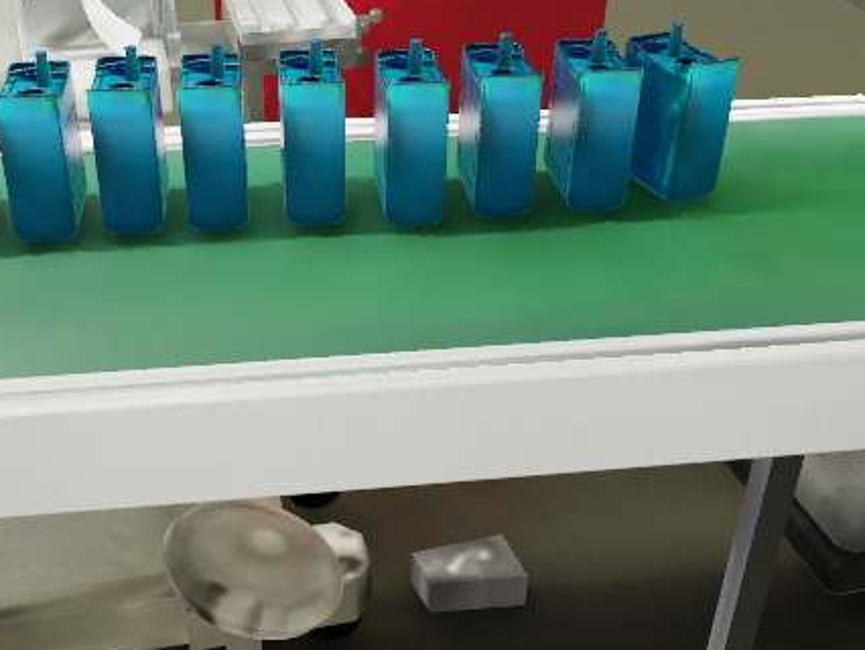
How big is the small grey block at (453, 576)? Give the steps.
Actual size ≈ 17.0 cm
Edges: (410, 582), (521, 568)
Size in pixels = sqrt((521 - 410)^2 + (582 - 568)^2) = 112 px
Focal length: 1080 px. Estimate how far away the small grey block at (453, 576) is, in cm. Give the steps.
Depth = focal length * actual size / size in pixels = 1080 * 17.0 / 112 = 163.9 cm
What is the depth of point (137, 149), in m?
0.822
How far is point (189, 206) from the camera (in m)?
0.851
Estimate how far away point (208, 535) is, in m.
1.235
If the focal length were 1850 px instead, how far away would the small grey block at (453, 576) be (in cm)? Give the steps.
Depth = focal length * actual size / size in pixels = 1850 * 17.0 / 112 = 280.8 cm
